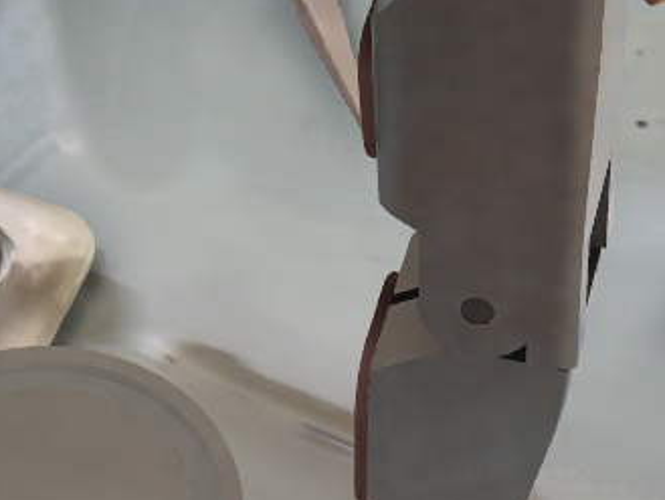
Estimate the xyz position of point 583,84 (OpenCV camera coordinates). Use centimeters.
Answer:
(3.4, -2.2, 46.8)

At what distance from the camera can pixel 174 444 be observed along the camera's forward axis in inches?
22.67

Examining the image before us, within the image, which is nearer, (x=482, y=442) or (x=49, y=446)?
(x=482, y=442)

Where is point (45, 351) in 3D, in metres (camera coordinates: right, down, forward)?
(-0.048, 0.017, 0.584)

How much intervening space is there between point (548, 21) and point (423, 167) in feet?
0.10

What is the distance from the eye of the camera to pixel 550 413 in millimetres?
509

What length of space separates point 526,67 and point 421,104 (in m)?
0.02

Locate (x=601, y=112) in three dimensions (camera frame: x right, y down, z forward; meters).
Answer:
(0.037, -0.019, 0.482)

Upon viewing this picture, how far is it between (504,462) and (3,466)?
0.10m

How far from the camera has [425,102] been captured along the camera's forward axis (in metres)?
0.48

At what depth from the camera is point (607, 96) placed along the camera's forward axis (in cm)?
48.8

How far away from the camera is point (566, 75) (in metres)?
0.47

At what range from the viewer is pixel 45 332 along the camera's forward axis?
0.68m

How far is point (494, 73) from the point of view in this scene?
18.51 inches

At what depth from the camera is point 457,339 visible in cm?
50.1

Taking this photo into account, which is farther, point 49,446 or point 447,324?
point 49,446

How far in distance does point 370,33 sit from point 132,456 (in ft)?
0.39

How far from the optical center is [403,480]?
20.61 inches

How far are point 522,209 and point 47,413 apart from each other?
0.12 m

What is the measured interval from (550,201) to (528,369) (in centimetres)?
3.3

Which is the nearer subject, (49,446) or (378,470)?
(378,470)
